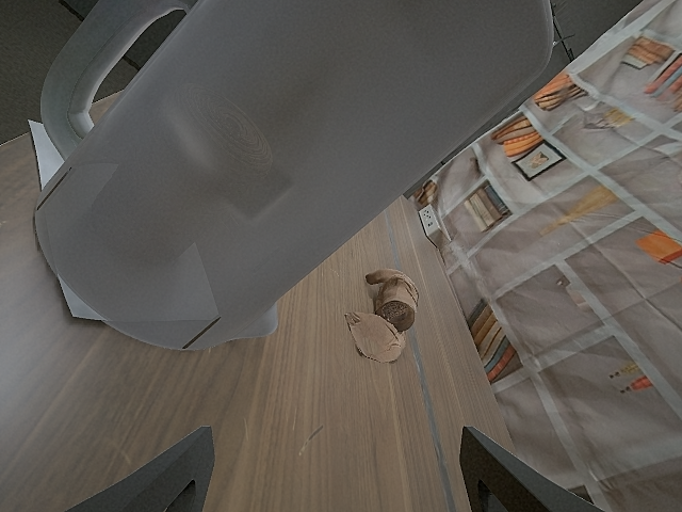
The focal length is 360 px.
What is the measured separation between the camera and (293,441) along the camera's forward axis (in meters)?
0.264

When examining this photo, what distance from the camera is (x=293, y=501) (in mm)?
236

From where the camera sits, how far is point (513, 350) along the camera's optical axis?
70.6cm

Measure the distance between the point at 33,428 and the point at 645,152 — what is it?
3.235 feet

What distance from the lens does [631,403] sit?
537 mm

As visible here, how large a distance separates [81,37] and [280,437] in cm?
28.2

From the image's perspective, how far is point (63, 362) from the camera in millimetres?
182

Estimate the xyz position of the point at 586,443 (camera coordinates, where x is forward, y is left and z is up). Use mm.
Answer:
(542, -368, -280)

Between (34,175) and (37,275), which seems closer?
(37,275)

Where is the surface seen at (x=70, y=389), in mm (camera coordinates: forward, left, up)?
(178, 132, -66)

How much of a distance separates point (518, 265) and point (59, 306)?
80.2cm

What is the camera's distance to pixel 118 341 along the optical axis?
0.684 feet

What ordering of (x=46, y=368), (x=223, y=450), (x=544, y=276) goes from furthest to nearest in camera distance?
(x=544, y=276) → (x=223, y=450) → (x=46, y=368)

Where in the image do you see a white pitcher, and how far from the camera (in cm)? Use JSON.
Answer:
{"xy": [358, 83], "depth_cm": 14.1}

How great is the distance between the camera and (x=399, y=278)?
1.598 feet

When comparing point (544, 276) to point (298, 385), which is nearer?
point (298, 385)

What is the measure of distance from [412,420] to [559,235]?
0.564 meters

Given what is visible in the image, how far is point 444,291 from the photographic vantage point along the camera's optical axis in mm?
845
